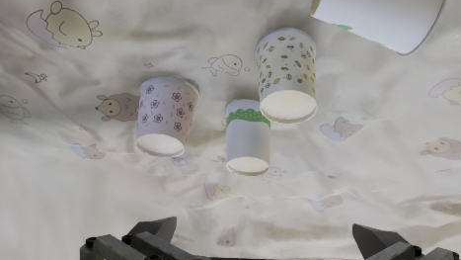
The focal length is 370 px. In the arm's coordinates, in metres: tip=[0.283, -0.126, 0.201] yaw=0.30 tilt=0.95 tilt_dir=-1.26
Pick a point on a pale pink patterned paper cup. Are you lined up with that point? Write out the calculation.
Pale pink patterned paper cup: at (168, 115)
Where the gripper would land if it went straight down: (264, 8)
Gap right in the picture ~ -0.098 m
Gap up in the picture ~ -0.108 m
Picture right, in the arm's axes = (cos(yaw), sin(yaw)) = (cos(0.30), sin(0.30)) = (0.955, 0.296)
Picture up, in the arm's axes = (-sin(yaw), cos(yaw)) = (-0.296, 0.955)
Move = gap right * picture right + gap up * picture up = -0.098 * (0.955, 0.296) + (-0.108) * (-0.296, 0.955) = (-0.062, -0.132) m
New position = tip + move = (0.283, -0.126) + (-0.062, -0.132) = (0.221, -0.258) m
Length of the move = sqrt((-0.062)**2 + (-0.132)**2) = 0.146 m
Lined up (within 0.02 m)? 0.146 >= 0.02, so no
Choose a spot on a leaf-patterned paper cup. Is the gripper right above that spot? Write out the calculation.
Leaf-patterned paper cup: at (289, 104)
Where the gripper would land if it went straight down: (264, 8)
Gap right in the picture ~ 0.027 m
Gap up in the picture ~ -0.055 m
Picture right, in the arm's axes = (cos(yaw), sin(yaw)) = (cos(0.30), sin(0.30)) = (0.955, 0.296)
Picture up, in the arm's axes = (-sin(yaw), cos(yaw)) = (-0.296, 0.955)
Move = gap right * picture right + gap up * picture up = 0.027 * (0.955, 0.296) + (-0.055) * (-0.296, 0.955) = (0.042, -0.045) m
New position = tip + move = (0.283, -0.126) + (0.042, -0.045) = (0.325, -0.171) m
Length of the move = sqrt(0.042**2 + (-0.045)**2) = 0.062 m
Lined up (within 0.02 m)? 0.062 >= 0.02, so no
